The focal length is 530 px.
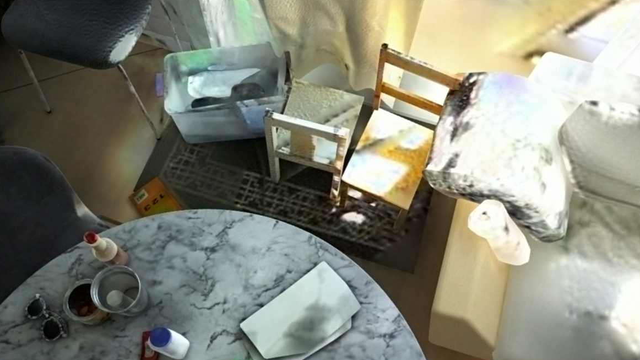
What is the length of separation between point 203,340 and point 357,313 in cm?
33.8

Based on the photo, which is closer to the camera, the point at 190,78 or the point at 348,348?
the point at 348,348

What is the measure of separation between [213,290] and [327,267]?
0.257m

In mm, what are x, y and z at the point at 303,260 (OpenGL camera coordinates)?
(-38, -184, -1210)

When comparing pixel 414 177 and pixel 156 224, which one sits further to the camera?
pixel 414 177

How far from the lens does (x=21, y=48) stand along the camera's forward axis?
1.787 metres

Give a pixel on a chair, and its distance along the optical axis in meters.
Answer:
(95, 20), 1.822 meters

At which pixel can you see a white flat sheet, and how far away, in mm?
[289, 323], 1140 mm

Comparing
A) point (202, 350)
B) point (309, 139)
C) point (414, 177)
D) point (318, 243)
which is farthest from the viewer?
point (414, 177)

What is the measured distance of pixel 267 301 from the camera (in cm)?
117.2

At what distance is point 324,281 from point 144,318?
15.61 inches

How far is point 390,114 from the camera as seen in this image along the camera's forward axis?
1.902m

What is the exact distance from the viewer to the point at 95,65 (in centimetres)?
175.1

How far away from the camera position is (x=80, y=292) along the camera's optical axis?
3.811ft

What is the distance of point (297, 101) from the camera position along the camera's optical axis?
6.276 feet

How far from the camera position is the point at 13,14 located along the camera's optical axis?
180.8 cm

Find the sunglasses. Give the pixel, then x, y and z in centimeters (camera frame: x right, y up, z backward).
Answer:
[47, 327], at (-57.3, -31.0, -112.2)

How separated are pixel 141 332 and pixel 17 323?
264 mm

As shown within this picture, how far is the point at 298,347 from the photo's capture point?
112.3 cm

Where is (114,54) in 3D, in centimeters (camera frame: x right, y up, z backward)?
(-66.8, 40.7, -174.7)
